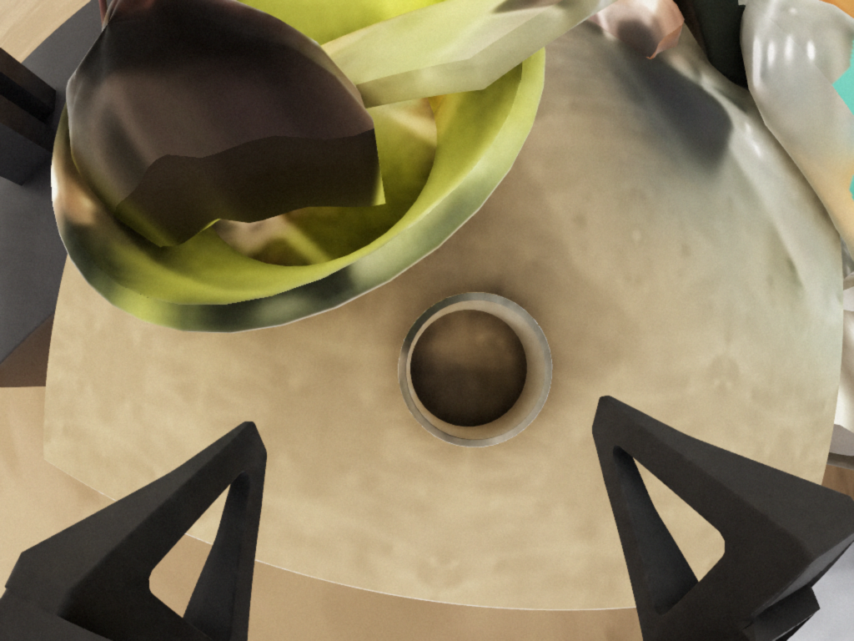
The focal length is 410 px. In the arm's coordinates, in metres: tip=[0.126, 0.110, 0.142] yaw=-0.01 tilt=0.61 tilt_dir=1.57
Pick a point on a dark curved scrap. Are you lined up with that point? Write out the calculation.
Dark curved scrap: pixel (163, 133)
Spot straight below the gripper: (428, 406)
Error right in the image ~ -0.068 m
Error up in the image ~ 0.085 m
Image right, in the arm's axes = (cos(yaw), sin(yaw)) = (cos(-0.01), sin(-0.01)) = (1.000, -0.010)
Image up, in the arm's axes = (-sin(yaw), cos(yaw)) = (0.010, 1.000)
Move = error right * image right + error up * image up = -0.068 * (1.000, -0.010) + 0.085 * (0.010, 1.000) = (-0.067, 0.086) m
Goal = tip + move = (0.126, 0.110) + (-0.067, 0.086) = (0.059, 0.196) m
Length of the move = sqrt((-0.067)**2 + 0.086**2) = 0.109 m
Lined up (within 0.02 m)? 0.109 >= 0.02, so no
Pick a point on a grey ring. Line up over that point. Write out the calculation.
Grey ring: pixel (474, 435)
Spot straight below the gripper: (428, 406)
Error right in the image ~ 0.017 m
Error up in the image ~ -0.010 m
Image right, in the arm's axes = (cos(yaw), sin(yaw)) = (cos(-0.01), sin(-0.01)) = (1.000, -0.010)
Image up, in the arm's axes = (-sin(yaw), cos(yaw)) = (0.010, 1.000)
Move = error right * image right + error up * image up = 0.017 * (1.000, -0.010) + (-0.010) * (0.010, 1.000) = (0.017, -0.010) m
Goal = tip + move = (0.126, 0.110) + (0.017, -0.010) = (0.143, 0.100) m
Length of the move = sqrt(0.017**2 + (-0.010)**2) = 0.01972 m
Lined up before moving (within 0.02 m)? 0.01972 < 0.02, so yes
